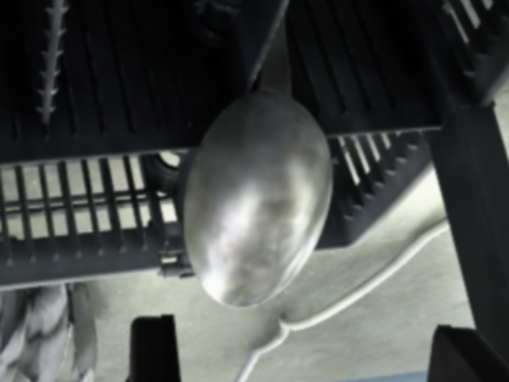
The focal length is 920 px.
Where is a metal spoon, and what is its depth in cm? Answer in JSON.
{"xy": [255, 161], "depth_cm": 21.8}
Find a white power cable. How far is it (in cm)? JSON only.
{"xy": [314, 318], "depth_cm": 66.9}
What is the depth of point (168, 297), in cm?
66.7
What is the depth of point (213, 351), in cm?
79.9
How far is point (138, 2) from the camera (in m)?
0.248
